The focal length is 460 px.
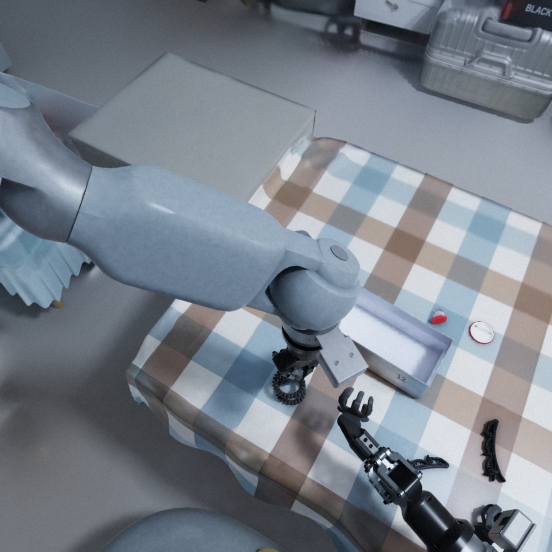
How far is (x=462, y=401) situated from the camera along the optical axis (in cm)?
76.6

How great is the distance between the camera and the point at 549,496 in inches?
27.22

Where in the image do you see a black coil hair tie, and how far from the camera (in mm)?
(280,392), 741 mm

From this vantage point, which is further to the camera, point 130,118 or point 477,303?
point 130,118

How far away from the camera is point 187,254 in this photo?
1.305 ft

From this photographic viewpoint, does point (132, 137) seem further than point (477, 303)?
Yes

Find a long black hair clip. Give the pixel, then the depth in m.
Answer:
[428, 465], 0.703 m

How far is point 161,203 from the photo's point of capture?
37.2 cm

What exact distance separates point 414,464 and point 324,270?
1.372 ft

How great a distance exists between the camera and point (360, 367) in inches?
20.21

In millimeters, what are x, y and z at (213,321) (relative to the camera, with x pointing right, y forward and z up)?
(-114, 835, -83)

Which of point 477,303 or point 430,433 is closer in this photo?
point 430,433

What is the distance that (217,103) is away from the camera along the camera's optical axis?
1.076 metres

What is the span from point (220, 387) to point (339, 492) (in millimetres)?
248

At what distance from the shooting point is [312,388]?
2.540ft

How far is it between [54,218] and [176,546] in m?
0.674

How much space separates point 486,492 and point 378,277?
1.299 feet

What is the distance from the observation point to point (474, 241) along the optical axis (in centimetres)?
93.8

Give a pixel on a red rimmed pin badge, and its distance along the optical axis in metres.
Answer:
(478,332), 0.829 metres

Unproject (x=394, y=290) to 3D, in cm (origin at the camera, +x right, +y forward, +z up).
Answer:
(22.5, 87.6, -2.8)
